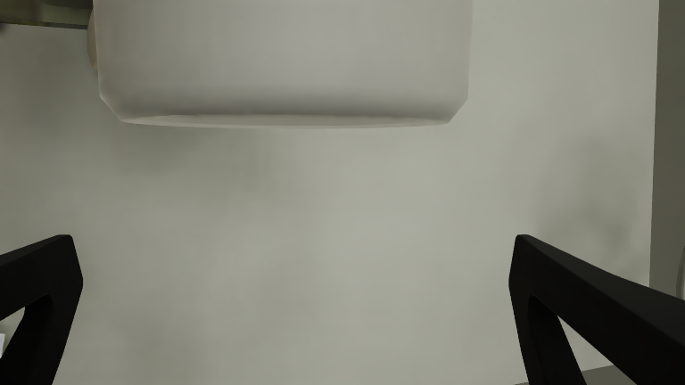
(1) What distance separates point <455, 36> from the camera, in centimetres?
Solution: 12.2 centimetres from the camera.
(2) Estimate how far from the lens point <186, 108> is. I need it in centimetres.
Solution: Around 11.1 centimetres.
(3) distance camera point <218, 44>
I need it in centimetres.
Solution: Close to 10.5 centimetres.
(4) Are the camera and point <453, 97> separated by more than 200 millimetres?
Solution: no
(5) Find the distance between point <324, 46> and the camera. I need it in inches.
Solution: Close to 4.1 inches.
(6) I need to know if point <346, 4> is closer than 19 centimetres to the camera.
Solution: yes
